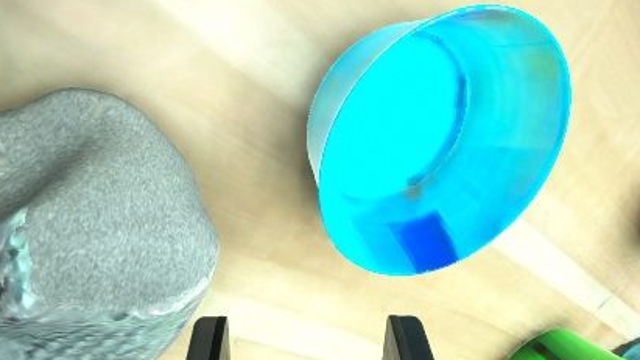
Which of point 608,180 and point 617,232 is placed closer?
point 608,180

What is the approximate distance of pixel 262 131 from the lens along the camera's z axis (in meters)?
0.192

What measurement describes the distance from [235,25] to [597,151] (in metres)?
0.262

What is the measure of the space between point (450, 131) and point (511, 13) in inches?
3.36

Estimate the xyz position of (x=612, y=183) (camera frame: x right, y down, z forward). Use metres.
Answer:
(0.214, 0.002, 0.325)

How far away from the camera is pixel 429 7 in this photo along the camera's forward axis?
0.195m

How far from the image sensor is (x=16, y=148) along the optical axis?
0.129 m

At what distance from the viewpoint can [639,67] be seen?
0.274m

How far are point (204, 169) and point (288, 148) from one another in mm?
41

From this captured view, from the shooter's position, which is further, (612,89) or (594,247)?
(594,247)

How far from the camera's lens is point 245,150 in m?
0.193

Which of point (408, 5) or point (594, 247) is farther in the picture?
point (594, 247)

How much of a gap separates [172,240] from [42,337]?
5.3cm

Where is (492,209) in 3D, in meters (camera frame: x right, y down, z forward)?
(0.085, 0.015, 0.216)

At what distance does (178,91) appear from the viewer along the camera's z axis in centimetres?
16.8

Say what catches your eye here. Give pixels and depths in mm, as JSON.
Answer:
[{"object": "blue bowl", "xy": [405, 122], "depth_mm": 217}]

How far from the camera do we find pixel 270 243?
0.225 metres

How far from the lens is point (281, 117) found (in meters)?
0.192
